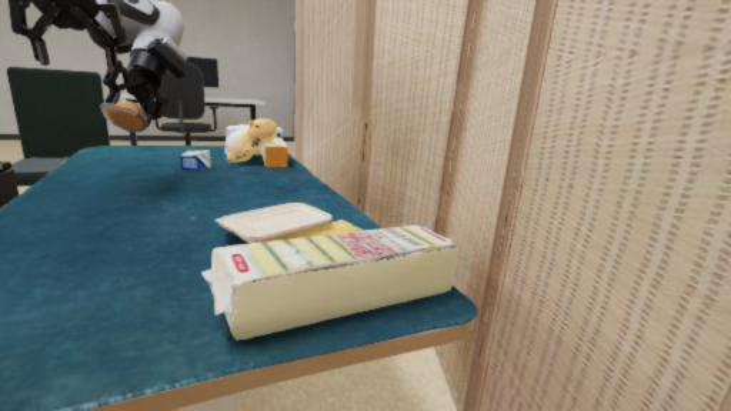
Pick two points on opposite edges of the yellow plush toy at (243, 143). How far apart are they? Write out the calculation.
True size ≈ 19.4 cm
Opposite edges: (227, 157), (271, 121)
Size in the image = √((271 - 227)² + (157 - 121)²) = 57 px
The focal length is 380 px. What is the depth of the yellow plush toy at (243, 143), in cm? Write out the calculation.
Depth = focal length · true size / size in the image = 380 · 19.4 / 57 = 129.3 cm
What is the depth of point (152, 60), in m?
0.884
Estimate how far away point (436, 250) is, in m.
0.517
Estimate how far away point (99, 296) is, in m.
0.484
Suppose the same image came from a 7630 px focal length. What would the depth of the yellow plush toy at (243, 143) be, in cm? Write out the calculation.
Depth = focal length · true size / size in the image = 7630 · 19.4 / 57 = 2596.9 cm
